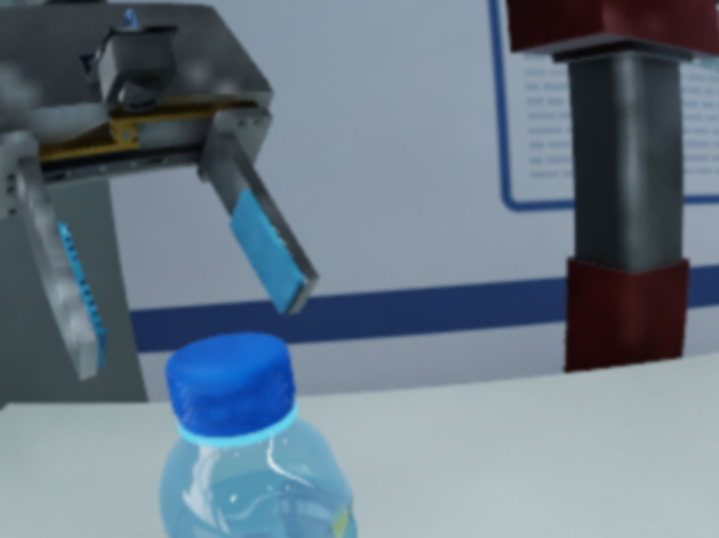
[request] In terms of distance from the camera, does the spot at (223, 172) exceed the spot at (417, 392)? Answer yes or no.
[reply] No
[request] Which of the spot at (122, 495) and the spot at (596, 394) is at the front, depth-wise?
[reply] spot at (122, 495)
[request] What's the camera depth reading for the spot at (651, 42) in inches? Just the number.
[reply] 22.8
